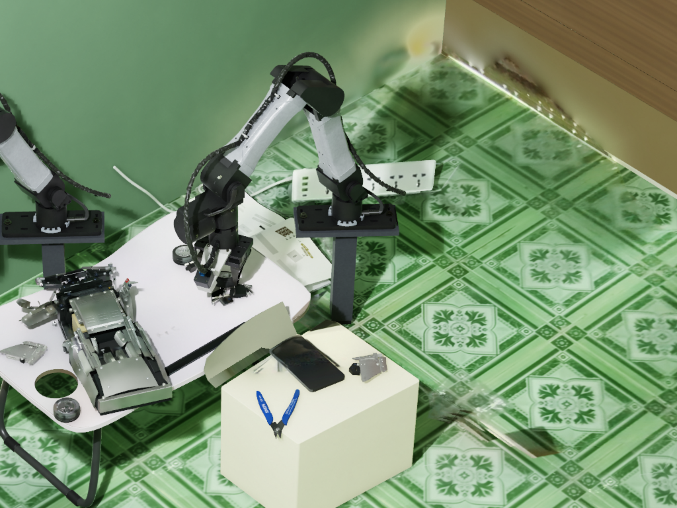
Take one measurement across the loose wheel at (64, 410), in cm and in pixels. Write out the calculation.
True span ~ 4.8 cm
Edge pixels: (53, 410), (79, 410)
Span in the image = 79 - 53 = 26 px
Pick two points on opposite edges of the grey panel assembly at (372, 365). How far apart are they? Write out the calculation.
True span ~ 7.5 cm
Edge pixels: (349, 371), (386, 363)
Span in the image = sqrt((386 - 349)**2 + (371 - 363)**2) = 38 px
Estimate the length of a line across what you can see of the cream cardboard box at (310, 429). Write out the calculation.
True span ~ 40.7 cm
Edge pixels: (231, 481), (404, 369)
Span in the image = sqrt((404 - 231)**2 + (481 - 369)**2) = 206 px
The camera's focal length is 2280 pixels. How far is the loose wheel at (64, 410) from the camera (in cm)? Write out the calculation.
Distance = focal length * true span / span in the image = 2280 * 4.8 / 26 = 420.9 cm
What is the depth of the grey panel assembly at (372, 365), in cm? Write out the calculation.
Distance = focal length * true span / span in the image = 2280 * 7.5 / 38 = 450.0 cm
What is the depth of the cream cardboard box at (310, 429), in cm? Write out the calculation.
Distance = focal length * true span / span in the image = 2280 * 40.7 / 206 = 450.5 cm
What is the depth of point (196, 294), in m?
4.49
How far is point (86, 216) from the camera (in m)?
4.59
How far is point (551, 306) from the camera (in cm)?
489.2
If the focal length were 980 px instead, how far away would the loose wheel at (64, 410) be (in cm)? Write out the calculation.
Distance = focal length * true span / span in the image = 980 * 4.8 / 26 = 180.9 cm
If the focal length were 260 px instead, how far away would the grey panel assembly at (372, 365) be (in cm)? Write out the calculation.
Distance = focal length * true span / span in the image = 260 * 7.5 / 38 = 51.3 cm
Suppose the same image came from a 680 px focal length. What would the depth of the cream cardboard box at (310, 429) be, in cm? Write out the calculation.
Distance = focal length * true span / span in the image = 680 * 40.7 / 206 = 134.3 cm
